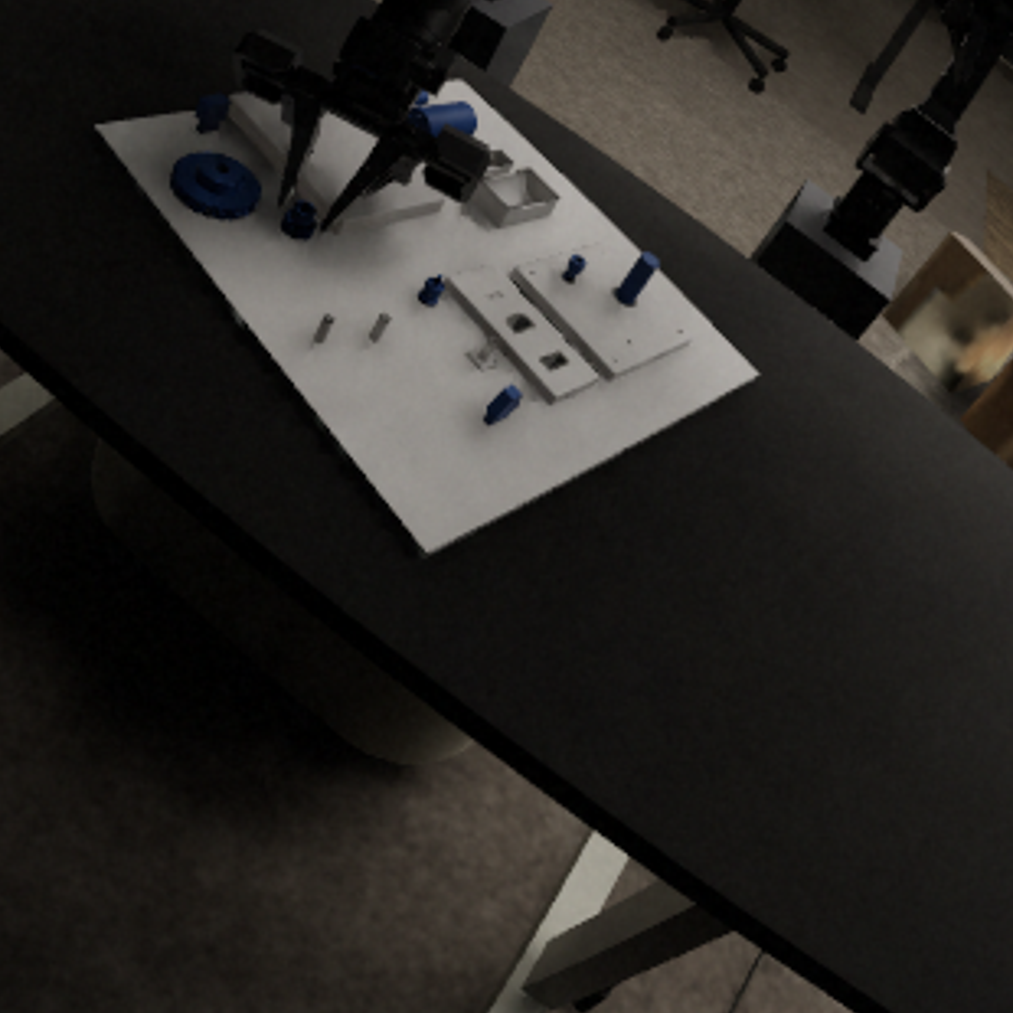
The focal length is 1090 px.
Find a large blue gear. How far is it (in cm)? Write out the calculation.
Pixel: (194, 178)
Endpoints: (173, 172), (257, 200)
Apparent size = √((257 − 173)² + (200 − 172)²) = 89 px
Real size ≈ 6.0 cm
Distance = focal length × real size ÷ apparent size = 1090 × 6.0 ÷ 89 = 73.5 cm
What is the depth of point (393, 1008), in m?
1.110
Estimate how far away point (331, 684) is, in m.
1.252
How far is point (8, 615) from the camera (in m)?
1.295
